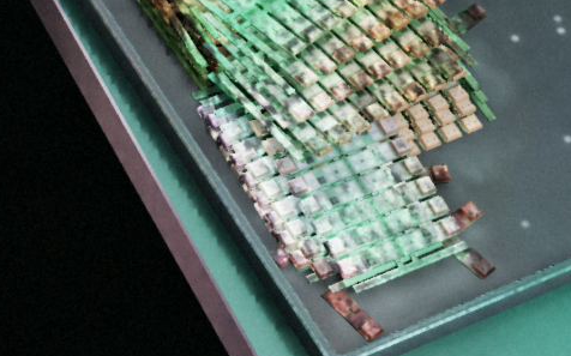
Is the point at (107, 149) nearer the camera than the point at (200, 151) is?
no

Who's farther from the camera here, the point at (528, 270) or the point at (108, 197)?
Probably the point at (108, 197).

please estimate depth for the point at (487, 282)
The depth is 6.1 ft.

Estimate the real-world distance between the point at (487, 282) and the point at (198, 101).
roughly 0.5 ft

